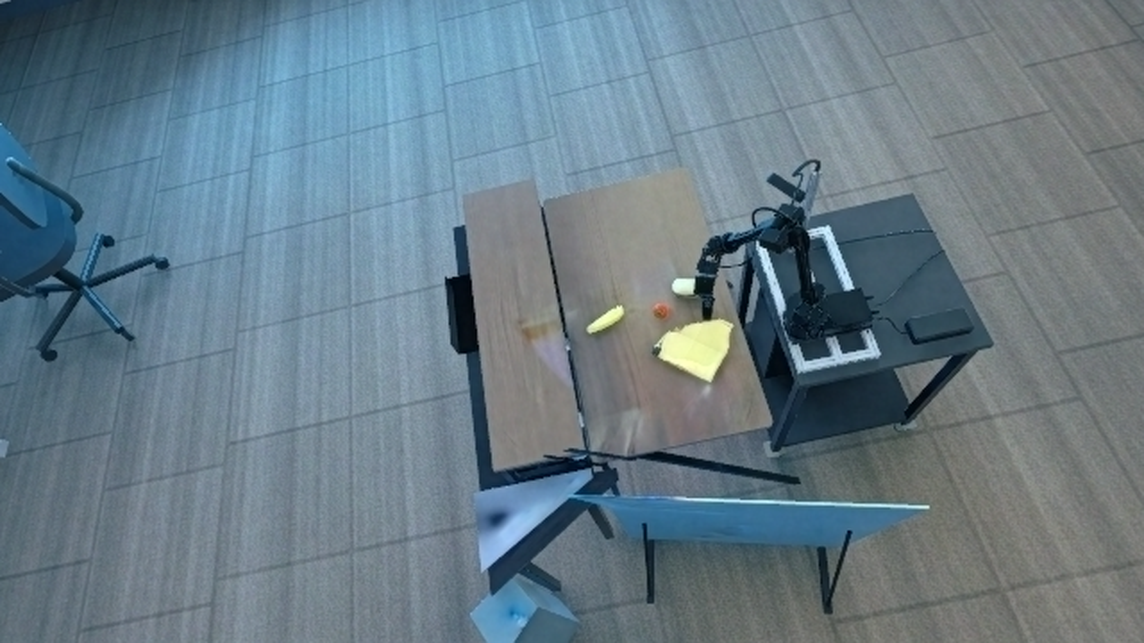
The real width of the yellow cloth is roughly 0.5 feet.
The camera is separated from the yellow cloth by 5.3 feet.
